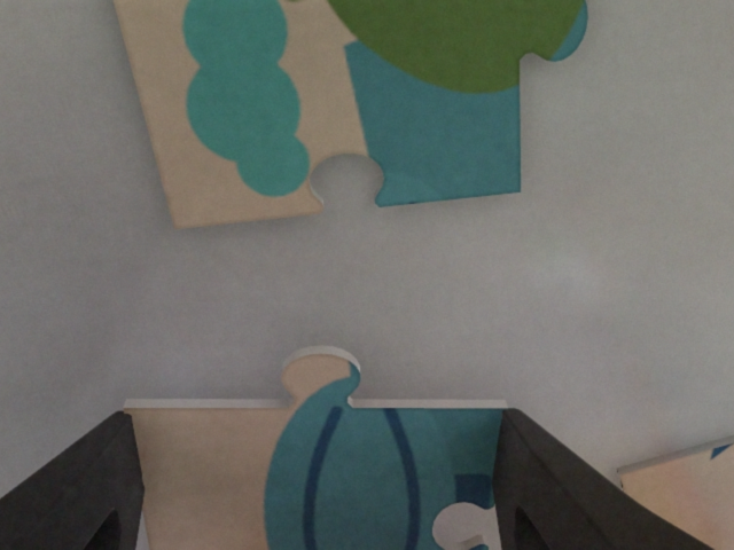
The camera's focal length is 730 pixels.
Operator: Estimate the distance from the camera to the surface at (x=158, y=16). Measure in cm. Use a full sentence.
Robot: The surface at (x=158, y=16) has a depth from the camera of 10.3 centimetres.
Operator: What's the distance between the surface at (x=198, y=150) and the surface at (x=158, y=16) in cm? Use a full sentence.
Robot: The 3D distance between the surface at (x=198, y=150) and the surface at (x=158, y=16) comes to 2.0 centimetres.
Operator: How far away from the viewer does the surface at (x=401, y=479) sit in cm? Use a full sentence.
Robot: From the viewpoint of this photo, the surface at (x=401, y=479) is 11.7 centimetres away.
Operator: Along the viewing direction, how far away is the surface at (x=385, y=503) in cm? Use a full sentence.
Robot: Looking through the camera, the surface at (x=385, y=503) is about 11.9 centimetres away.
